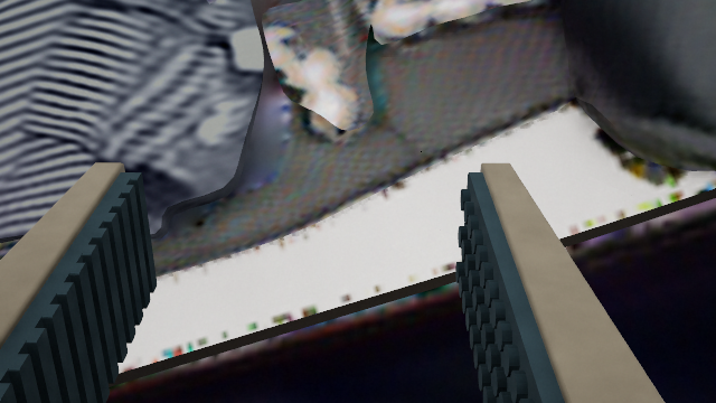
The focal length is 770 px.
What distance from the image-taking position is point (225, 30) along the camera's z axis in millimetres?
319

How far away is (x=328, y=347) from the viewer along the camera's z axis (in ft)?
1.13

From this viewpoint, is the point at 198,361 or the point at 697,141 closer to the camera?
the point at 697,141

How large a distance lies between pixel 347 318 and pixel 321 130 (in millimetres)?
90

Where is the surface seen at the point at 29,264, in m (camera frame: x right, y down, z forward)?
(-0.036, 0.007, 0.085)

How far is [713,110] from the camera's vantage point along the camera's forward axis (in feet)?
0.97

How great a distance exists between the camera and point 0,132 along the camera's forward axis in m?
0.30

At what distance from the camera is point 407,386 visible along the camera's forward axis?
33.7 centimetres

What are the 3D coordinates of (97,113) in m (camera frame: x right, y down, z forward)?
(-0.102, -0.035, 0.302)

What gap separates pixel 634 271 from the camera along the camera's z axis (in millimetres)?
354

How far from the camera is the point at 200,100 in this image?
1.004ft

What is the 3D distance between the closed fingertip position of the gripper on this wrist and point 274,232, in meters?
0.19

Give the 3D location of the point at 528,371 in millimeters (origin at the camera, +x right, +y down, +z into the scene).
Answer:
(16, 16, 71)

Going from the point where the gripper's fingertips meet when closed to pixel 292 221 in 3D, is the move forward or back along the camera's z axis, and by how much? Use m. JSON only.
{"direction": "forward", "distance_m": 0.190}

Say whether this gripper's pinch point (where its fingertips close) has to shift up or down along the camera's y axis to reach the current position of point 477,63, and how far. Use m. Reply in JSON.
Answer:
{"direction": "up", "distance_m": 0.061}

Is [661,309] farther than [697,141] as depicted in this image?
Yes

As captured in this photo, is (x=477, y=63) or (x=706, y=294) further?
(x=706, y=294)

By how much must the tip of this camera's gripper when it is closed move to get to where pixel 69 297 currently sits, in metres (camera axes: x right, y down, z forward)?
(-0.023, 0.007, -0.034)

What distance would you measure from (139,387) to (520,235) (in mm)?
284

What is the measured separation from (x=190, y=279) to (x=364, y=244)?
0.229 feet

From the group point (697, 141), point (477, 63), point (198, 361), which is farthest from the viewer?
point (198, 361)

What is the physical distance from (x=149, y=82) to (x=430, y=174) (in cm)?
11.9

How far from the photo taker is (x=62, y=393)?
82 mm

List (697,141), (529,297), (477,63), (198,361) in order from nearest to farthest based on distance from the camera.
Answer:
(529,297)
(697,141)
(477,63)
(198,361)

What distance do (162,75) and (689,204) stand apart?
230 mm

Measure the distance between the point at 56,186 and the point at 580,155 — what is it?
20.9cm

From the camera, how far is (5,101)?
301 mm
